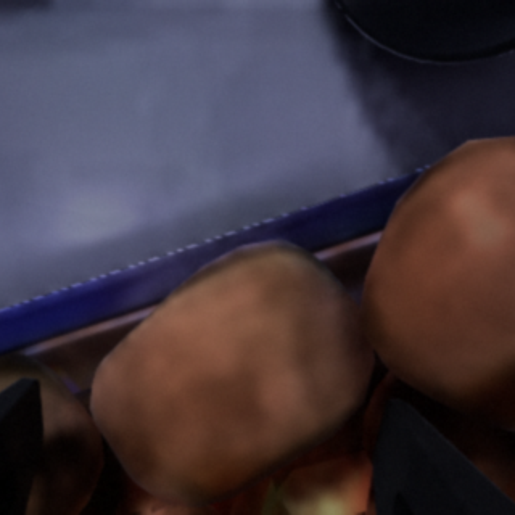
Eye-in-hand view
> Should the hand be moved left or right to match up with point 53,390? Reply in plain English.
To line up with point 53,390, the gripper must shift left.
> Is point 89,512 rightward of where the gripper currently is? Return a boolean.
False
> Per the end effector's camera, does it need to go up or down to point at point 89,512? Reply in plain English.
In the gripper's camera frame, the direction toward point 89,512 is down.
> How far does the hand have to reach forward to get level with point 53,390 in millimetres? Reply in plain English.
In the pointing direction, the distance still to close between the jaws and point 53,390 is 12 mm.
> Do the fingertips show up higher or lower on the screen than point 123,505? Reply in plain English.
In the photo, the fingertips appear higher than point 123,505.
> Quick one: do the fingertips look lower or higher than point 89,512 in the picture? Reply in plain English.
The fingertips are higher in the picture.
